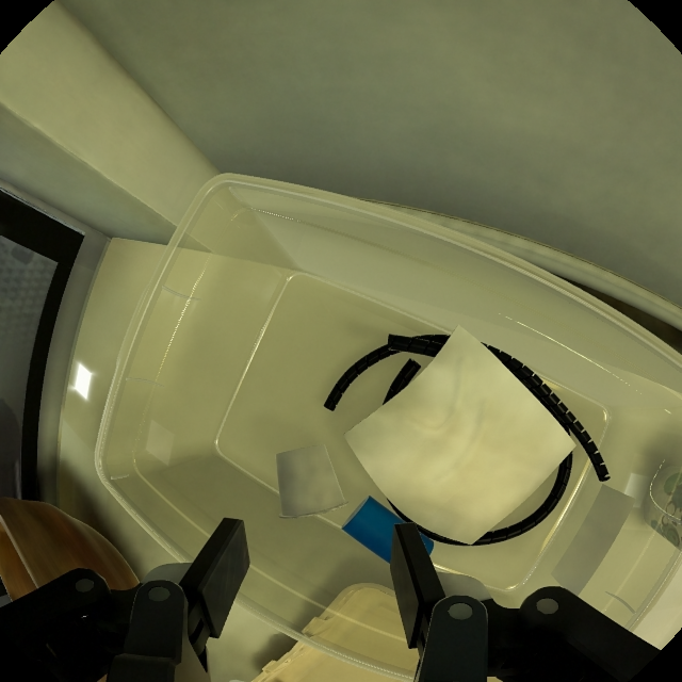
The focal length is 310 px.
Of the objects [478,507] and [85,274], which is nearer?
[478,507]

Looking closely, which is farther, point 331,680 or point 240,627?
point 240,627

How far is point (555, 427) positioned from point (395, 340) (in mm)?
127

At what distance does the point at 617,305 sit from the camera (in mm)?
337

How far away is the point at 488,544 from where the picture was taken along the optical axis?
17.4 centimetres

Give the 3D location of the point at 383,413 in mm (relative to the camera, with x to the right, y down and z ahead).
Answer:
(28, 49, 202)

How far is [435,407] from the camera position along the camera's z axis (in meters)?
0.198

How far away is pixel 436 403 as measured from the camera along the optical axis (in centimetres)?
19.8

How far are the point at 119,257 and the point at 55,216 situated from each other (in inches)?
5.01

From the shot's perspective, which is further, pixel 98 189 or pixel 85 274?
pixel 85 274

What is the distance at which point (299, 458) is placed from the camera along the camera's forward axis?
187mm

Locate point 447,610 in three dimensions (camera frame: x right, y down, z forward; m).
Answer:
(0.022, 0.055, 0.043)

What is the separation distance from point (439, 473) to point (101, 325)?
1.320ft

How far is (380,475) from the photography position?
0.196m

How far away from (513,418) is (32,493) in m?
0.658

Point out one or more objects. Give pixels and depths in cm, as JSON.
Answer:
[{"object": "blue cylinder", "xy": [373, 523], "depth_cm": 17.5}, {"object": "black flexible tube", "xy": [546, 395], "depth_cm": 18.0}, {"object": "white napkin", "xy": [455, 486], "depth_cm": 18.7}]

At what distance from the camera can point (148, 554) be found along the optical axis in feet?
0.801

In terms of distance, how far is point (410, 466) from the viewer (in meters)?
0.194
